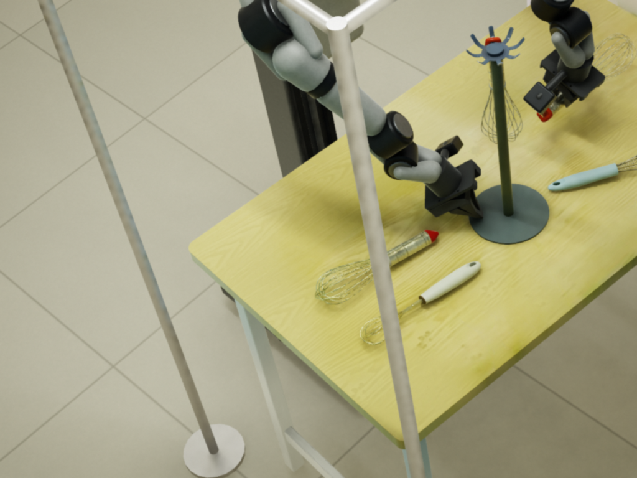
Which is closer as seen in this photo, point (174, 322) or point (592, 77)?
point (592, 77)

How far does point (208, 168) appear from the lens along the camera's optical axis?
373.4cm

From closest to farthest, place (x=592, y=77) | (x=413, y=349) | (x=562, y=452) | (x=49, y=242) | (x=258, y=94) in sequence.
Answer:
(x=413, y=349)
(x=592, y=77)
(x=562, y=452)
(x=49, y=242)
(x=258, y=94)

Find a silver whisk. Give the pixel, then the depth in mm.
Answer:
(410, 249), 2436 mm

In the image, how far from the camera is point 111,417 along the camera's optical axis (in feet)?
10.645

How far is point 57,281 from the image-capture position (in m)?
3.549

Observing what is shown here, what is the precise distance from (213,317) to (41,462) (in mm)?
534

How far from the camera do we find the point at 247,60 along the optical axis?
399.9 cm

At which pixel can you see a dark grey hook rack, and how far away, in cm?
(511, 224), 246.5 cm

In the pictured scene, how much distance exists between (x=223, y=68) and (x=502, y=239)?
5.664 ft

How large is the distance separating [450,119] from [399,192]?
0.673 feet

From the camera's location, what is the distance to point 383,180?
8.491ft

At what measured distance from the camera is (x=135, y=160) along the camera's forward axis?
12.461 feet

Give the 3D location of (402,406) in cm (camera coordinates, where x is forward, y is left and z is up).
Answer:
(192.2, -11.5, -23.0)

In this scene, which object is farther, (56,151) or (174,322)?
(56,151)

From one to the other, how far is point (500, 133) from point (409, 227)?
277mm

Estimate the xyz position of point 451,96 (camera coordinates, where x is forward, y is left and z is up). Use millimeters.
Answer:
(2708, -256, 276)

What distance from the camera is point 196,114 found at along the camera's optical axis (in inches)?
152.79

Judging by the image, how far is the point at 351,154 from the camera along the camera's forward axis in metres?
1.561
